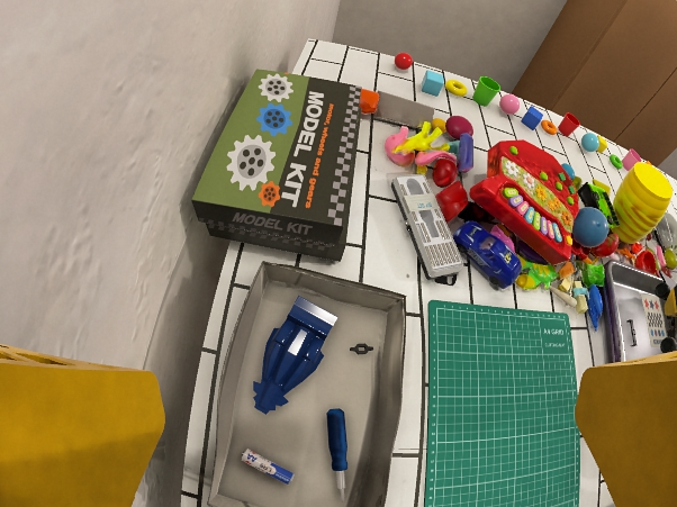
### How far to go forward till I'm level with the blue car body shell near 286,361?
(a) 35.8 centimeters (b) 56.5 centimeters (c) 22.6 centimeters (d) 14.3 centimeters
(c) 22.6 centimeters

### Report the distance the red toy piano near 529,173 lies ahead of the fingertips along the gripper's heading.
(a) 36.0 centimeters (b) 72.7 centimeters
(a) 36.0 centimeters

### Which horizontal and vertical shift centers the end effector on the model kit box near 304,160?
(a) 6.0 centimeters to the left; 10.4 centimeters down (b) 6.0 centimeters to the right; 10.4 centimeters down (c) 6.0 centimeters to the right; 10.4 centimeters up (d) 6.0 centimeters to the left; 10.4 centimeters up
(d) 6.0 centimeters to the left; 10.4 centimeters up

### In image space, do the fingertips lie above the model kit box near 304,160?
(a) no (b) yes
(a) no

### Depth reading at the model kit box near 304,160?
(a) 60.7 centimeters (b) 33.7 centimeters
(b) 33.7 centimeters

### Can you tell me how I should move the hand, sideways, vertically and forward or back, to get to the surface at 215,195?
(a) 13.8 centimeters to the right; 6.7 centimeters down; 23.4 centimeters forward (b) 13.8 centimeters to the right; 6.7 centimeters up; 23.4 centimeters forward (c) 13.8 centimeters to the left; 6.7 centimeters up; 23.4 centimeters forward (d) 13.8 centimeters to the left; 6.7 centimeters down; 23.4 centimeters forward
(c) 13.8 centimeters to the left; 6.7 centimeters up; 23.4 centimeters forward

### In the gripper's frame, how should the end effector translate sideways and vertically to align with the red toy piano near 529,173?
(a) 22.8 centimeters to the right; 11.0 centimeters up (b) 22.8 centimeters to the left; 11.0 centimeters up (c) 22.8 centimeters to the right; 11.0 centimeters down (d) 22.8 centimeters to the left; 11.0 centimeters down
(a) 22.8 centimeters to the right; 11.0 centimeters up

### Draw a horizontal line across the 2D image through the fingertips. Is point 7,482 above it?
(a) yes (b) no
(b) no

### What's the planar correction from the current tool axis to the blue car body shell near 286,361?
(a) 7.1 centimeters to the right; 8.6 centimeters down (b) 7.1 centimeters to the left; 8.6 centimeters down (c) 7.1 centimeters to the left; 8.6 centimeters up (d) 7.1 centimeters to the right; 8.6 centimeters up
(b) 7.1 centimeters to the left; 8.6 centimeters down

